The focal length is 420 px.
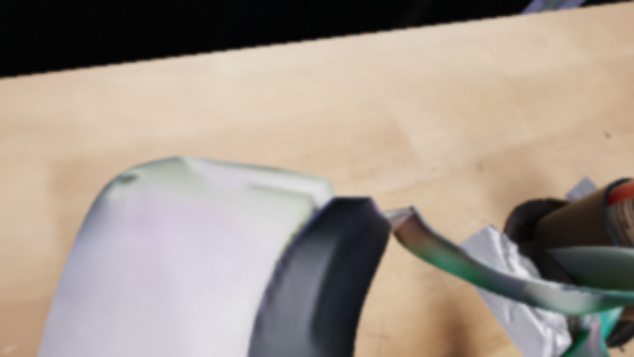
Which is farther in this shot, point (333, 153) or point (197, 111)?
point (333, 153)

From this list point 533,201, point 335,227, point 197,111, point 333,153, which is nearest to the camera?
point 335,227

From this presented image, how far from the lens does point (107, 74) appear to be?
284mm

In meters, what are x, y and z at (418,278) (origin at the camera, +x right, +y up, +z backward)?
(0.061, -0.064, -0.310)

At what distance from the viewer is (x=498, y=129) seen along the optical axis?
0.403m

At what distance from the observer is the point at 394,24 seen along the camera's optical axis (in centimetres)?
89.0

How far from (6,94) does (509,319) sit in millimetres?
371

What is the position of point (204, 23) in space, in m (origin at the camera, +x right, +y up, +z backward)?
(-0.175, 0.239, -0.607)

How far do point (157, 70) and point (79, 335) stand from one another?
0.249 m

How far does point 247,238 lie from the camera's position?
0.455 feet

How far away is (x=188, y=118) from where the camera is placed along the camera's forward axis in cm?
29.5

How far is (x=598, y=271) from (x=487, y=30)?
31.9 centimetres

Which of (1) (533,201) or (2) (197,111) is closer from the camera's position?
(2) (197,111)

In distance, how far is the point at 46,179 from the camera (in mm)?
239

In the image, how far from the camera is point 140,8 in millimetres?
558

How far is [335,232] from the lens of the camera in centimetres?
15.7

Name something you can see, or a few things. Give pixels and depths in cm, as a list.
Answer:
- vr headset [201, 276]: 12.1 cm
